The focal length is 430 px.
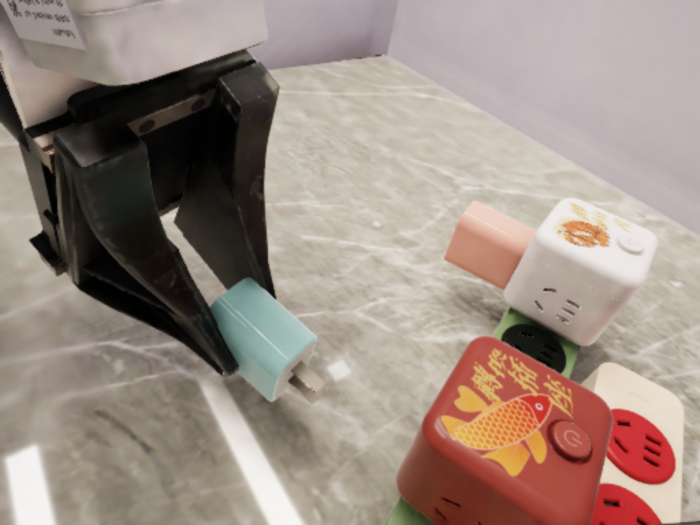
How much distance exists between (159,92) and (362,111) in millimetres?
415

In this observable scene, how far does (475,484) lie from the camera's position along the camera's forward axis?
0.456ft

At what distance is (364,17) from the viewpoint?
0.667 meters

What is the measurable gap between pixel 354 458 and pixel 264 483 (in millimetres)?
46

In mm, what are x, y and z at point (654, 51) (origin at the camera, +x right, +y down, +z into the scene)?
(304, -211, 430)

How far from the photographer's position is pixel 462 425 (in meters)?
0.144

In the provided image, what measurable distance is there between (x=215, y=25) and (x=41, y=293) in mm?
256

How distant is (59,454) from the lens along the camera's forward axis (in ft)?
0.674

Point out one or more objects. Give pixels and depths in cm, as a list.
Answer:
- white cube plug (587,239): 23.0 cm
- salmon pink plug (469,249): 26.9 cm
- light blue plug (268,347): 17.8 cm
- red cube plug (540,454): 14.0 cm

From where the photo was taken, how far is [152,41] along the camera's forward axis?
0.079m

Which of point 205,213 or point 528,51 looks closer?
point 205,213

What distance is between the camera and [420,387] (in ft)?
0.840

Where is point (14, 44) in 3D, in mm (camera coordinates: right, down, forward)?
(-76, -49, 97)

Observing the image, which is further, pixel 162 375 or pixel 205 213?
pixel 162 375

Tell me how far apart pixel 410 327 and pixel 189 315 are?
0.159 metres

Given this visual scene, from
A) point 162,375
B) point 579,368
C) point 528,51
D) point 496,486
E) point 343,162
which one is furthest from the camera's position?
point 528,51

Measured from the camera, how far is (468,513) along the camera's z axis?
0.151 metres

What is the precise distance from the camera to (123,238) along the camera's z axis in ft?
0.456
